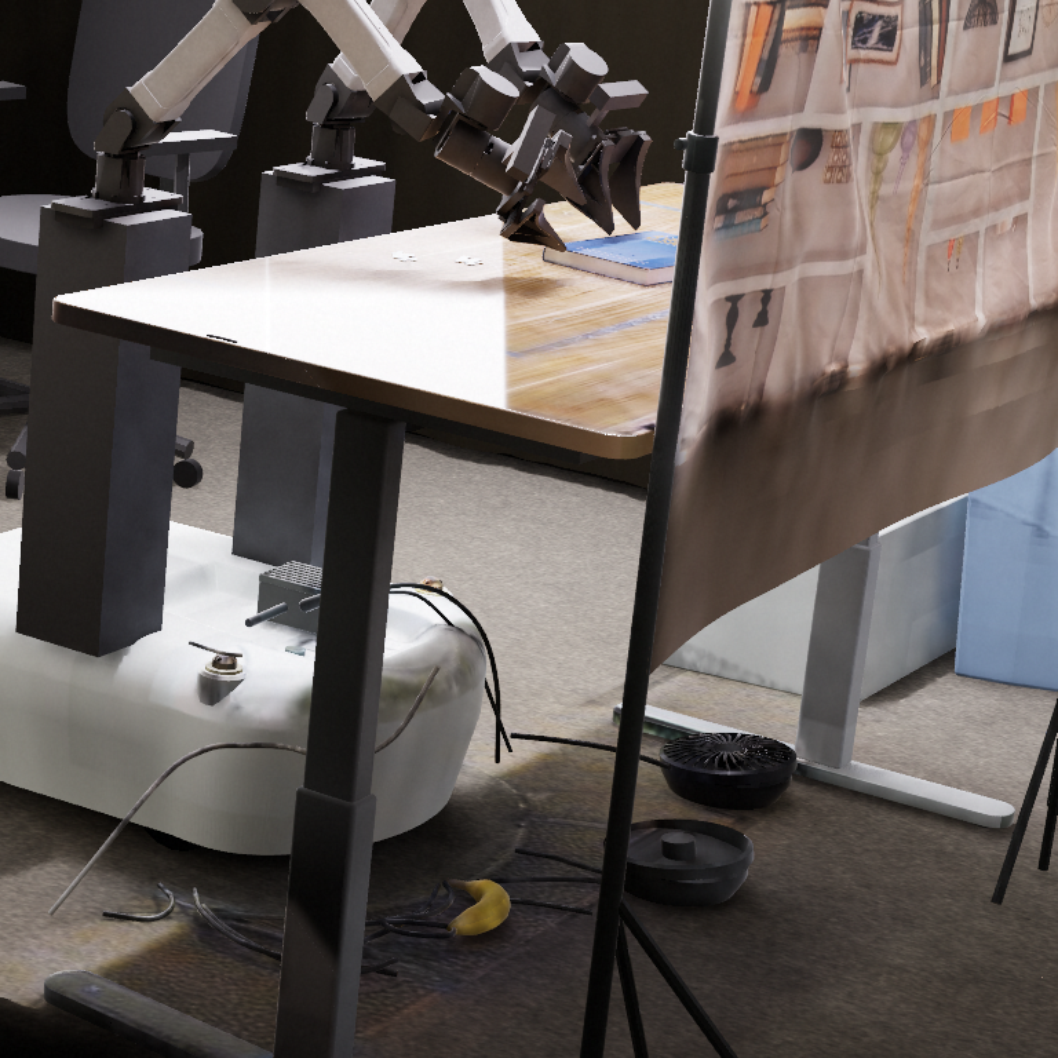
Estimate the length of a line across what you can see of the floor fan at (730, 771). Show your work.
Actual size: about 19.5 cm
Edges: (662, 771), (793, 771)
Size in pixels = 793 - 662 = 131 px
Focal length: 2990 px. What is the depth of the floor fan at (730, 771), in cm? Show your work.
Distance = focal length * actual size / size in pixels = 2990 * 19.5 / 131 = 445.1 cm
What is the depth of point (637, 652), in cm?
307.9
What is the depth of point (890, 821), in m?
4.48
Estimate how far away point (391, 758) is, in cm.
402.6
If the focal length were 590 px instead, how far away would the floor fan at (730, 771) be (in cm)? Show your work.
Distance = focal length * actual size / size in pixels = 590 * 19.5 / 131 = 87.8 cm
